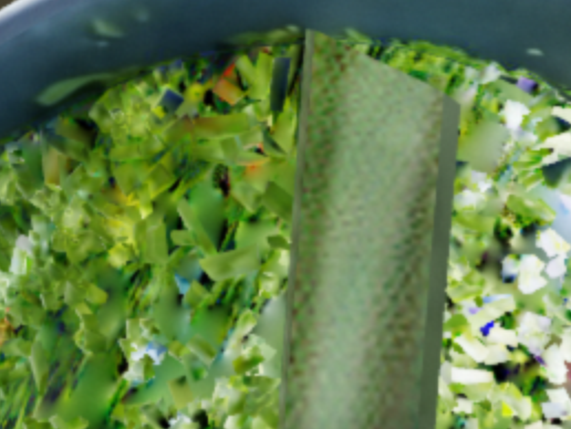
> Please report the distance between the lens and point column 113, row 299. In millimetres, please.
Around 190 millimetres.
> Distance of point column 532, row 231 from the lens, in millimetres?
That's 173 millimetres.
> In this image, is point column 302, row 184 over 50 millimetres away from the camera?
Yes
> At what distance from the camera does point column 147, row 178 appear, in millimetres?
Looks like 197 millimetres.
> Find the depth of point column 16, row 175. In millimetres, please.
Close to 207 millimetres.
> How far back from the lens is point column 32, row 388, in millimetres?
Somewhere near 189 millimetres.
